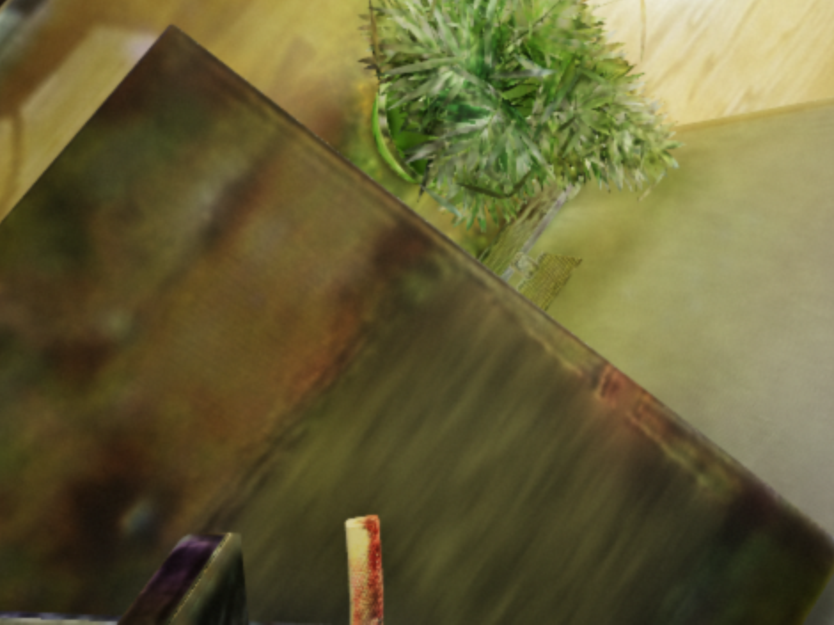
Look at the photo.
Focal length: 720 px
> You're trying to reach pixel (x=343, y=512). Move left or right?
left
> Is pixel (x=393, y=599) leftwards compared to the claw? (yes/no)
yes
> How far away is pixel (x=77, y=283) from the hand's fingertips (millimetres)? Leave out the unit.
183
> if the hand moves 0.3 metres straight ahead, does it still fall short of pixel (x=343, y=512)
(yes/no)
no
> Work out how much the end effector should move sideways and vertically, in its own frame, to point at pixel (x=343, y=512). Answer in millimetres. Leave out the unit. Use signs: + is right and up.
-69, -72
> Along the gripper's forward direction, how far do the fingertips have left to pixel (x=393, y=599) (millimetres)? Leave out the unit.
133
